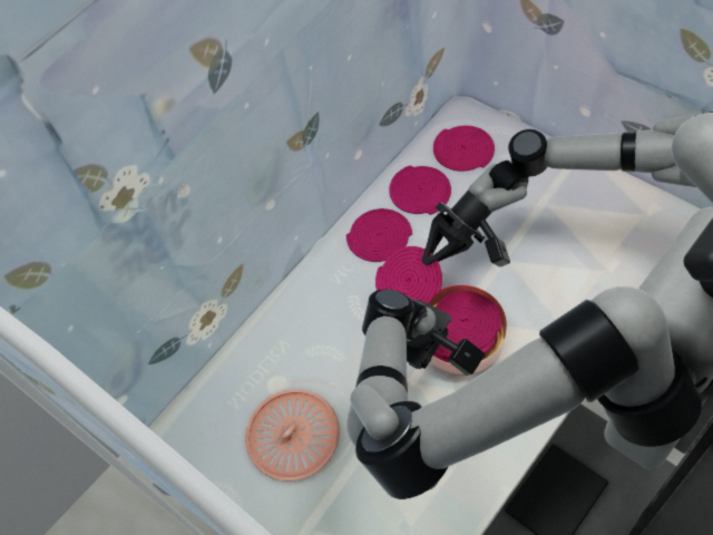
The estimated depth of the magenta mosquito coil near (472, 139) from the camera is 1.69 metres.
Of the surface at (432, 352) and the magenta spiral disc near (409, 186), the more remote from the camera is the magenta spiral disc near (409, 186).
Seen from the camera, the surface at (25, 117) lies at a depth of 0.89 metres.
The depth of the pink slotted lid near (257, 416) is 1.42 metres.
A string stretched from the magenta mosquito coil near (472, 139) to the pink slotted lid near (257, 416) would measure 0.72 metres.
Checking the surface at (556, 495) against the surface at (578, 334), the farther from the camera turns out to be the surface at (556, 495).
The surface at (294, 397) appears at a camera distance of 1.43 metres.
